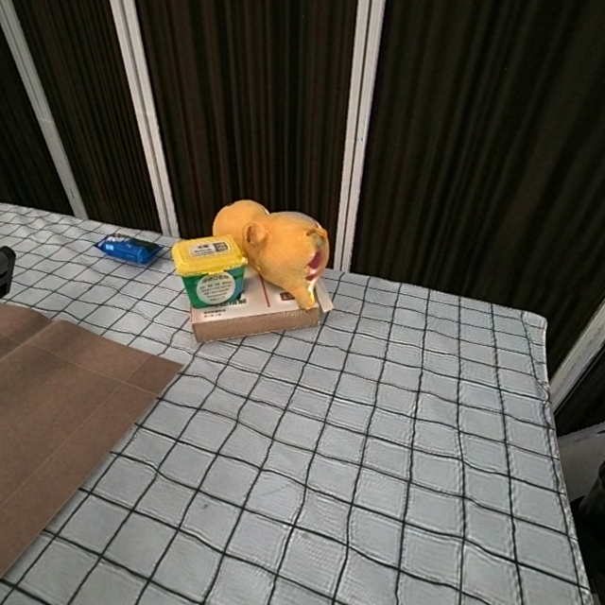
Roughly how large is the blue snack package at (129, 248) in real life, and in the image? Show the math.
Real size: about 10.6 cm
Endpoints: (101, 241), (155, 256)
Size in pixels = sqrt((155 - 101)^2 + (256 - 241)^2) = 56 px
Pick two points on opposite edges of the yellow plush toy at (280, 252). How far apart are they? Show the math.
Real size: about 10.3 cm
Endpoints: (262, 276), (310, 217)
Size in pixels = sqrt((310 - 262)^2 + (276 - 217)^2) = 76 px
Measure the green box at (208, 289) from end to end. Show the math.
Real size: about 7.3 cm
Endpoints: (187, 293), (242, 284)
Size in pixels = sqrt((242 - 187)^2 + (293 - 284)^2) = 56 px
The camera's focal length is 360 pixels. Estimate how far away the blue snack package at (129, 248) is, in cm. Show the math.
Distance = focal length * real size / size in pixels = 360 * 10.6 / 56 = 68.1 cm
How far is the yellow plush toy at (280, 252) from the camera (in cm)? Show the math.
Distance = focal length * real size / size in pixels = 360 * 10.3 / 76 = 48.8 cm
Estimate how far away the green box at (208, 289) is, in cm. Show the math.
Distance = focal length * real size / size in pixels = 360 * 7.3 / 56 = 46.9 cm
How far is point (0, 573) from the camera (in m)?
0.287
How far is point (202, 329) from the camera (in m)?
0.483
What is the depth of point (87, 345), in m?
0.482
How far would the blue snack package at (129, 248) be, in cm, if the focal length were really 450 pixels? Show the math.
Distance = focal length * real size / size in pixels = 450 * 10.6 / 56 = 85.2 cm
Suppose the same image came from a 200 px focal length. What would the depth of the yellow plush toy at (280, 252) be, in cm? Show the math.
Distance = focal length * real size / size in pixels = 200 * 10.3 / 76 = 27.1 cm
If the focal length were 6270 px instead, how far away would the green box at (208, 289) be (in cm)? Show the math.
Distance = focal length * real size / size in pixels = 6270 * 7.3 / 56 = 817.3 cm
